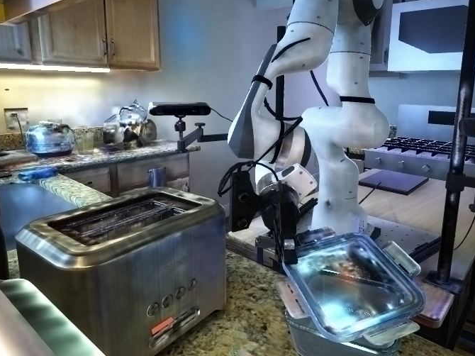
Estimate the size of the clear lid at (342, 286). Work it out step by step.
Actual span ≈ 19.7 cm
Endpoints: (286, 273), (424, 305)
Span in the image = √((424 − 286)² + (305 − 273)²) = 142 px
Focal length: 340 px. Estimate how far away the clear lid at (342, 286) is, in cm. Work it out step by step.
Distance from the camera = focal length × actual span ÷ span in the image = 340 × 19.7 ÷ 142 = 47.2 cm
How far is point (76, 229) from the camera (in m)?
0.497
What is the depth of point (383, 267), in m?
0.540
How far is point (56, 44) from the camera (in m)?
1.835
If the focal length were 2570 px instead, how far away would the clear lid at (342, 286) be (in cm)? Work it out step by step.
Distance from the camera = focal length × actual span ÷ span in the image = 2570 × 19.7 ÷ 142 = 356.5 cm
